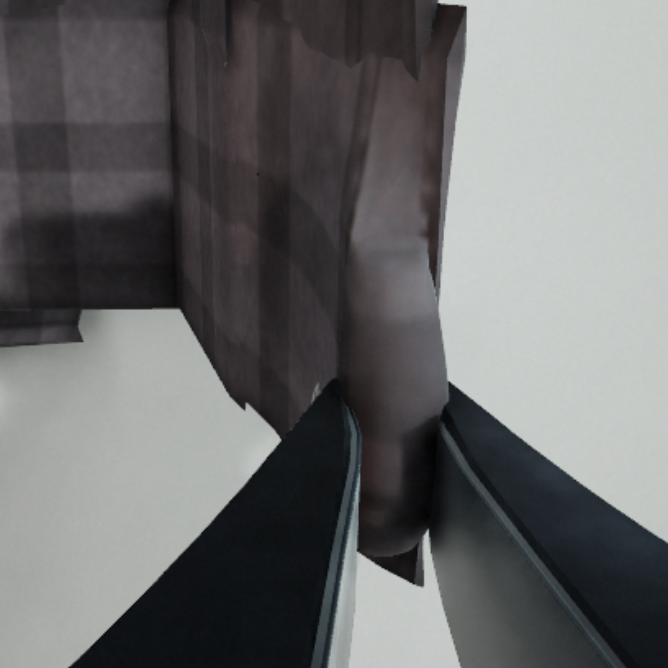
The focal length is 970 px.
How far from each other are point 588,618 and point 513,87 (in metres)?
0.295

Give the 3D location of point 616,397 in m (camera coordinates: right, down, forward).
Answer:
(0.125, 0.028, 0.435)

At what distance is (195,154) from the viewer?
22.5cm

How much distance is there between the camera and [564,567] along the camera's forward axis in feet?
0.276

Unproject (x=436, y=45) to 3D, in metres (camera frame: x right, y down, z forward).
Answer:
(0.013, -0.037, 0.125)

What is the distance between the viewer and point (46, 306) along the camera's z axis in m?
0.271

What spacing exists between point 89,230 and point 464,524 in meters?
0.186

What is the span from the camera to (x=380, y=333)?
0.117 m

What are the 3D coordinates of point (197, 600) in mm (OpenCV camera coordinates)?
(-11, 21, 77)

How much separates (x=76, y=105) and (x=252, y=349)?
9.8 centimetres

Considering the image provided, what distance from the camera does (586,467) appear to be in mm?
444

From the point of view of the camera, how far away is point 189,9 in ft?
0.711

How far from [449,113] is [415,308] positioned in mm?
26

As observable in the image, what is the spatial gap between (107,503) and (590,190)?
21.8 cm

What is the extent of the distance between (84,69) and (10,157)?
31mm

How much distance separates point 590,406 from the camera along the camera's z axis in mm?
430

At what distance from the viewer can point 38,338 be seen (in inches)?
11.50

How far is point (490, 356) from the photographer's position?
1.285 ft
